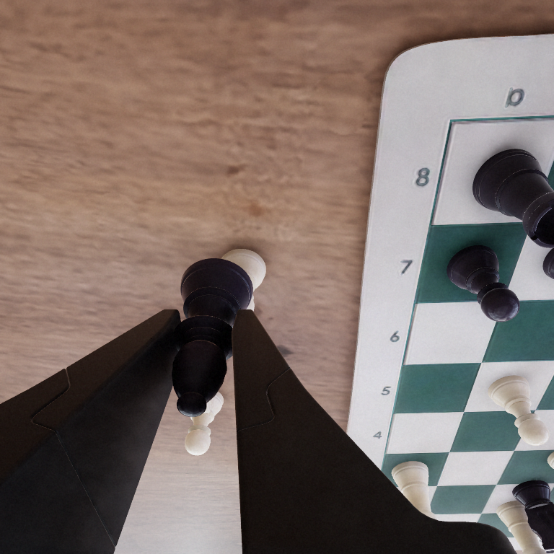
sensor-to-spot at column 126, row 311 distance	183mm
distance from camera to the spot at column 166, row 494	275mm
shallower of the white pawn at column 512, row 391 and the spot at column 511, row 305	the spot at column 511, row 305
